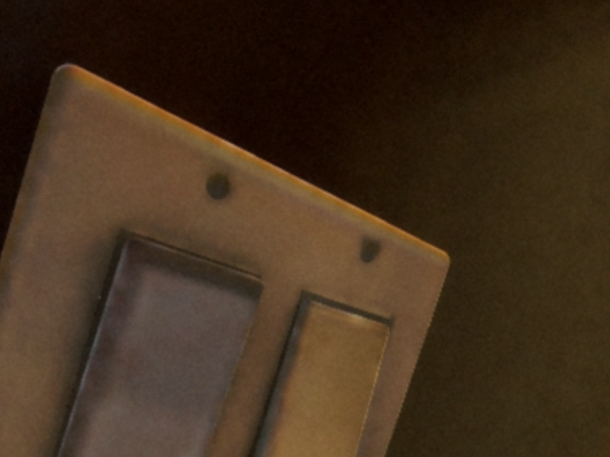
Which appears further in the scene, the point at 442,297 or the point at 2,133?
the point at 442,297

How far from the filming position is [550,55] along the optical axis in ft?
0.545

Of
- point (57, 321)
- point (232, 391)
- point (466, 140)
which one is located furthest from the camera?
point (466, 140)

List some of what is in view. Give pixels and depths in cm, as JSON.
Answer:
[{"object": "light switch", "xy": [151, 417], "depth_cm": 6.4}]

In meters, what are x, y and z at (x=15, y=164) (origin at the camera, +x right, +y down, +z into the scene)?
(-0.052, -0.012, 0.057)

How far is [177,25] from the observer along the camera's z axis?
0.255 ft

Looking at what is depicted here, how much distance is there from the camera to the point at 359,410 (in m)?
0.104

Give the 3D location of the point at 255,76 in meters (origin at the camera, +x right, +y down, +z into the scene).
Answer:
(-0.014, -0.032, 0.090)

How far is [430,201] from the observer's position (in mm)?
134

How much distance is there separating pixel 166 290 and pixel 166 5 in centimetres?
5.5

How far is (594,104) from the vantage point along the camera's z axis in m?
0.189

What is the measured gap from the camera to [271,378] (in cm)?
8.8

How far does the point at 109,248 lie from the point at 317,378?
5.9cm

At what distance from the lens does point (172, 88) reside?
0.253 ft

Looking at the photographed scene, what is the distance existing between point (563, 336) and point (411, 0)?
15.3cm

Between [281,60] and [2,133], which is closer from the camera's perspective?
[2,133]

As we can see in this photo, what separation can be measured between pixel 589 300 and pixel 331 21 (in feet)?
0.570

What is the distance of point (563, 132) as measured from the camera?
6.99 inches
